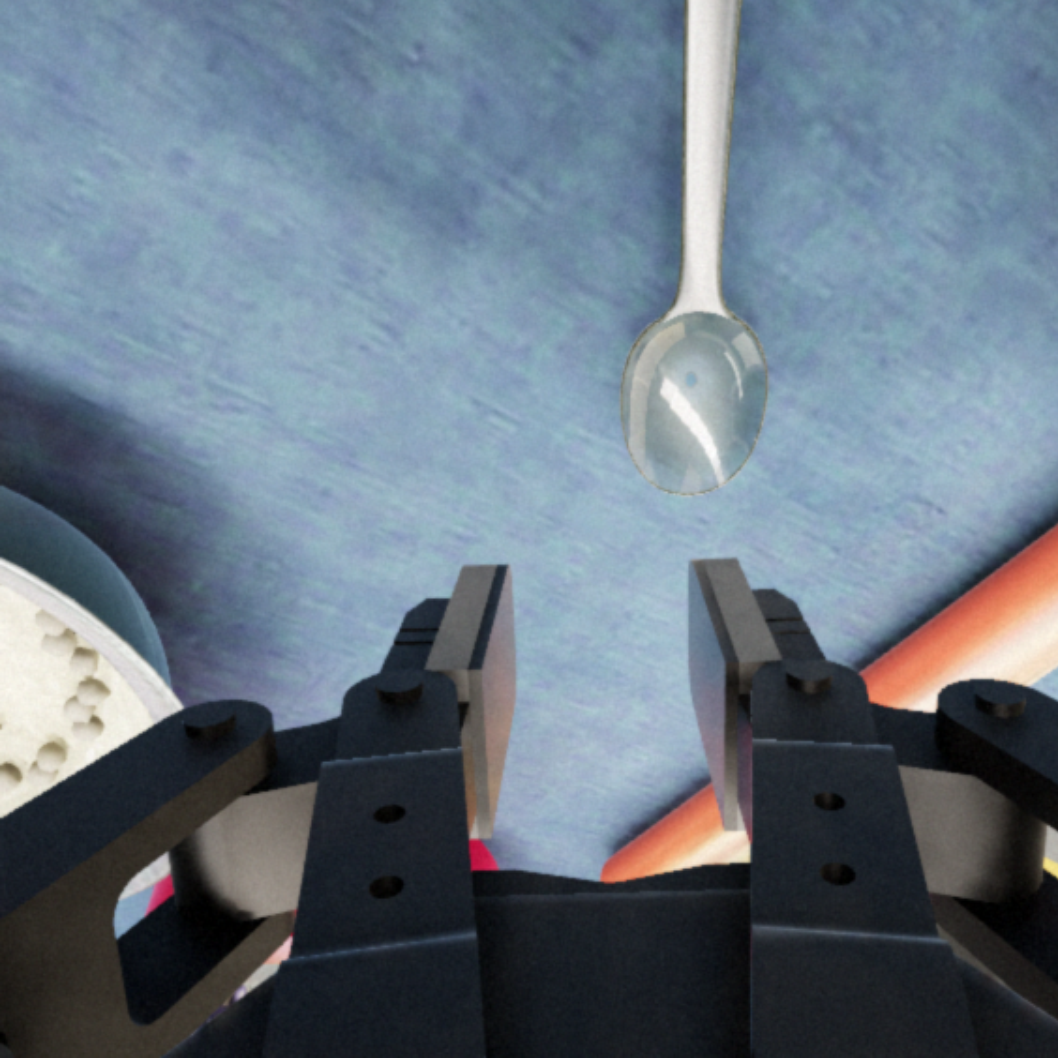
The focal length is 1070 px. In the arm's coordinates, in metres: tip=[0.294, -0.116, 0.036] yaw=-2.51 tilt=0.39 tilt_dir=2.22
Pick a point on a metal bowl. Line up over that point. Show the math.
Metal bowl: at (45, 558)
Spot straight below the gripper: (591, 356)
Gap right in the image ≈ -0.107 m
Gap up in the image ≈ -0.024 m
Image right, in the arm's axes = (cos(yaw), sin(yaw)) = (cos(-2.51), sin(-2.51)) = (-0.807, -0.590)
Image up, in the arm's axes = (-sin(yaw), cos(yaw)) = (0.590, -0.807)
Move = gap right × image right + gap up × image up = -0.107 × (-0.807, -0.590) + (-0.024) × (0.590, -0.807) = (0.072, 0.082) m
Target = tip + move = (0.294, -0.116) + (0.072, 0.082) = (0.366, -0.034) m
Distance to move = √(0.072² + 0.082²) = 0.109 m
Lined up before moving (within 0.02 m)? 0.109 ≥ 0.02, so no
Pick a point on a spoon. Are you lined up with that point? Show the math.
Spoon: at (666, 383)
Spot straight below the gripper: (591, 356)
Gap right in the image ≈ 0.015 m
Gap up in the image ≈ -0.006 m
Image right, in the arm's axes = (cos(yaw), sin(yaw)) = (cos(-2.51), sin(-2.51)) = (-0.807, -0.590)
Image up, in the arm's axes = (-sin(yaw), cos(yaw)) = (0.590, -0.807)
Move = gap right × image right + gap up × image up = 0.015 × (-0.807, -0.590) + (-0.006) × (0.590, -0.807) = (-0.016, -0.004) m
Target = tip + move = (0.294, -0.116) + (-0.016, -0.004) = (0.278, -0.120) m
Distance to move = √((-0.016)² + (-0.004)²) = 0.016 m
Lined up (within 0.02 m)? 0.016 < 0.02, so yes
